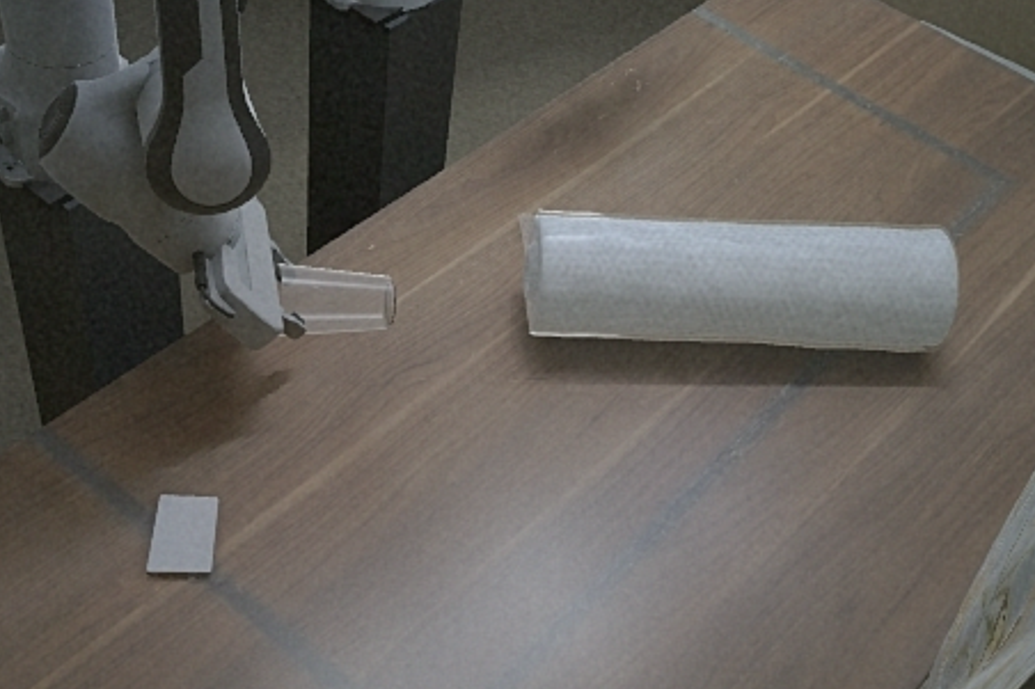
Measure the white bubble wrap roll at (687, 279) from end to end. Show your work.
True size: about 42.7 cm
Opposite edges: (524, 274), (959, 289)
Size in pixels = sqrt((959 - 524)^2 + (289 - 274)^2) = 435 px
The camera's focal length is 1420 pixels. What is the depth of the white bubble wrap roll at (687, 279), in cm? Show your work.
Distance = focal length * true size / size in pixels = 1420 * 42.7 / 435 = 139.4 cm
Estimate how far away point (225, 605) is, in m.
1.20
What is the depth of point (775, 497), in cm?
132.9
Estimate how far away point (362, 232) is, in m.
1.51
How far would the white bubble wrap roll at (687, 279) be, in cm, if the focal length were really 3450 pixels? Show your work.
Distance = focal length * true size / size in pixels = 3450 * 42.7 / 435 = 338.7 cm
